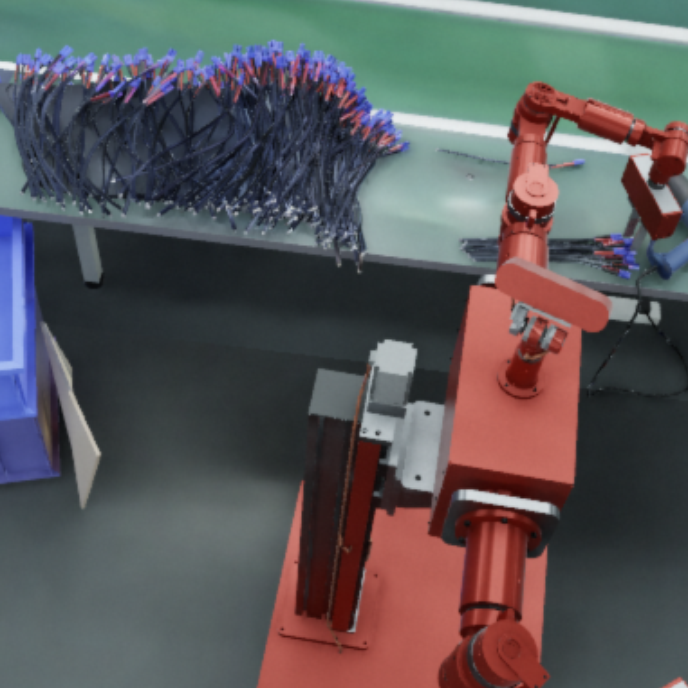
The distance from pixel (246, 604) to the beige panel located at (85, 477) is 0.47 metres.
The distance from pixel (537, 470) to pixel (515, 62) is 1.44 metres.
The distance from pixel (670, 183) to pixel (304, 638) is 1.23 metres.
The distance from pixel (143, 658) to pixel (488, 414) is 1.34 metres.
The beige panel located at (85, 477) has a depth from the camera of 2.48 metres.
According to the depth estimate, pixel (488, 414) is 1.47 metres from the camera.
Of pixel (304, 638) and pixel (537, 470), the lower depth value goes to pixel (537, 470).
